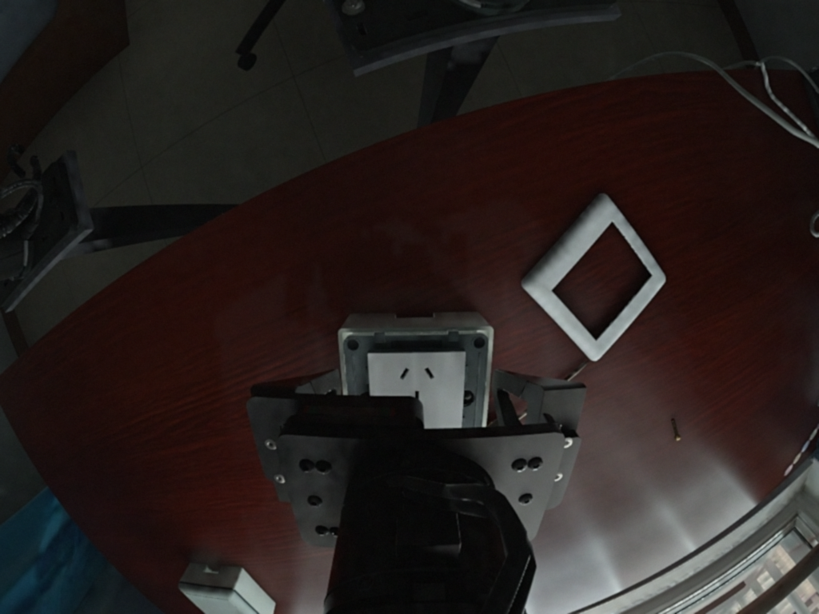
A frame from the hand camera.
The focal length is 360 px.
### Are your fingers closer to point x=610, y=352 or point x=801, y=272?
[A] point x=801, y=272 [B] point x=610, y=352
[B] point x=610, y=352

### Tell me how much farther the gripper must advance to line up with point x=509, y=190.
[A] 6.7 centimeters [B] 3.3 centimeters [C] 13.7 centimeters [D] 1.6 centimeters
[B] 3.3 centimeters

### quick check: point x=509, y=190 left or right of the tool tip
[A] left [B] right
[B] right

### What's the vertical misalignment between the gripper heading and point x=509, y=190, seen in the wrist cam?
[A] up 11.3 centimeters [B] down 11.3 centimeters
[A] up 11.3 centimeters

